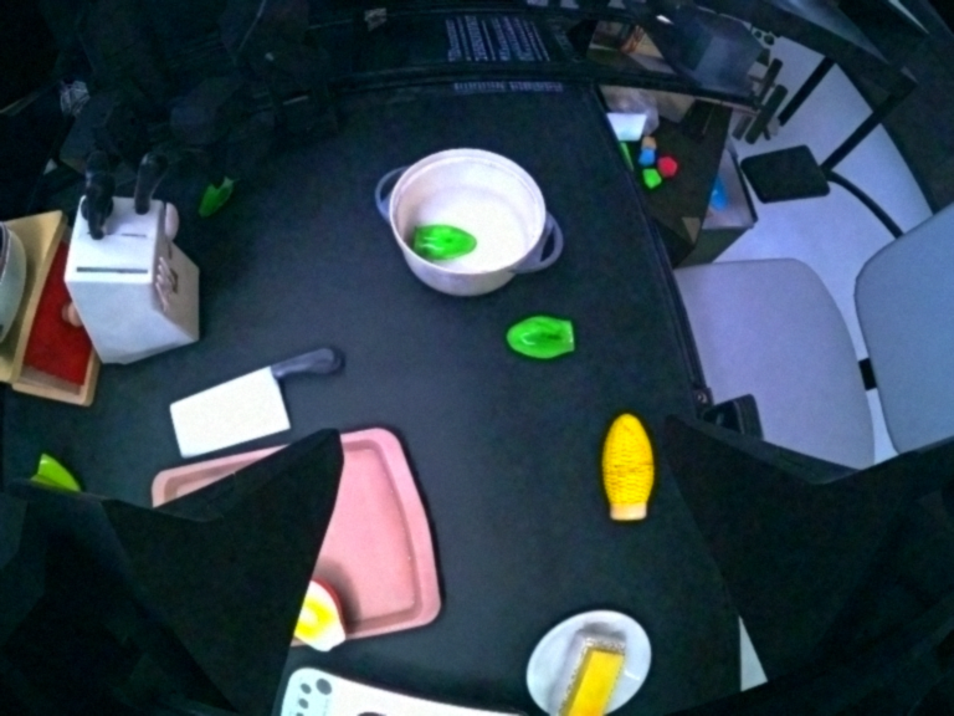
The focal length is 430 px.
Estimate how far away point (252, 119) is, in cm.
39.4
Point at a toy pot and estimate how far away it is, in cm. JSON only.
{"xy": [513, 198], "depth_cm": 34.6}
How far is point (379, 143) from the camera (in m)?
0.389
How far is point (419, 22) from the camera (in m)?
0.460
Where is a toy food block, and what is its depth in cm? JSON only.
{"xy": [555, 705], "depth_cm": 24.1}
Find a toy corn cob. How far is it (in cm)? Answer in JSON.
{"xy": [627, 495], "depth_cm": 28.2}
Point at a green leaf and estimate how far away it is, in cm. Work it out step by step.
Location: (545, 332)
Edges: (506, 336), (573, 336)
Apparent span = 573 - 506 = 67 px
Actual span ≈ 5.3 cm
Distance = focal length * actual span / apparent span = 430 * 5.3 / 67 = 34.0 cm
